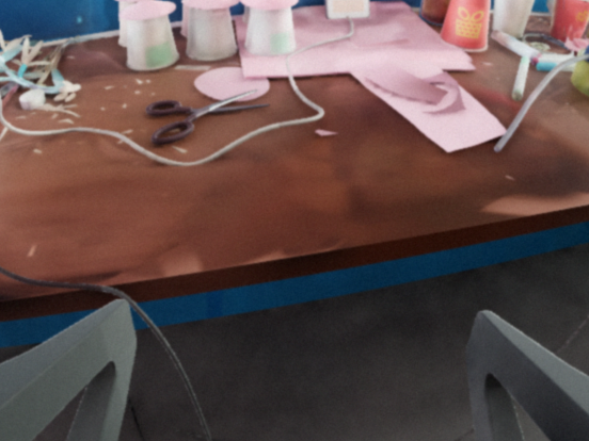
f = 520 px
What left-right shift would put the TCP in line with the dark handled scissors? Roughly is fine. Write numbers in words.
Left: fourteen centimetres
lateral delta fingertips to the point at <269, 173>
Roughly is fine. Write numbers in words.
Left: three centimetres
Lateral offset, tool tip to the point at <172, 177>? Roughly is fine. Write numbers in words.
Left: twelve centimetres
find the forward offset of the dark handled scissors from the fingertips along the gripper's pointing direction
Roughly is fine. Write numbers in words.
Thirty-seven centimetres
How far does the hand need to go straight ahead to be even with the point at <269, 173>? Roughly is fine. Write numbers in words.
Thirty-three centimetres
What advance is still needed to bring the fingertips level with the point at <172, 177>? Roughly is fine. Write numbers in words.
Thirty-two centimetres
